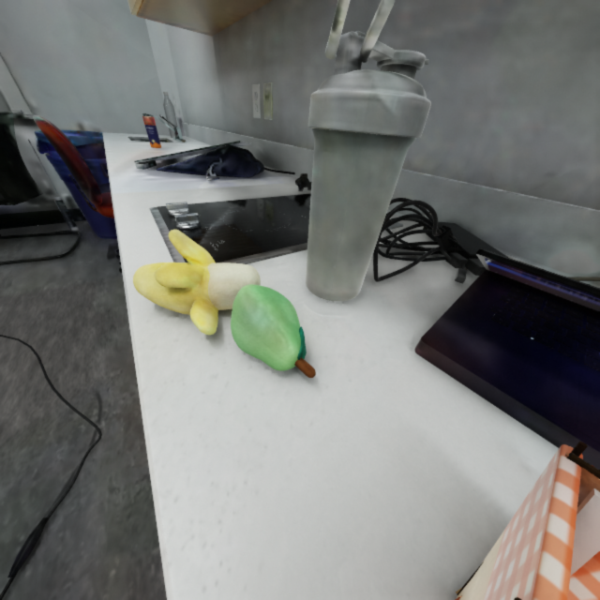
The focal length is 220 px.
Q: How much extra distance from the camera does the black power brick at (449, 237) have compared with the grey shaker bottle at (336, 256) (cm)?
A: 12.0 cm
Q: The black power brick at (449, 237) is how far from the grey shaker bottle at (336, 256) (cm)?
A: 24.0 cm
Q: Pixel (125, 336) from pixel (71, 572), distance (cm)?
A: 95.9 cm
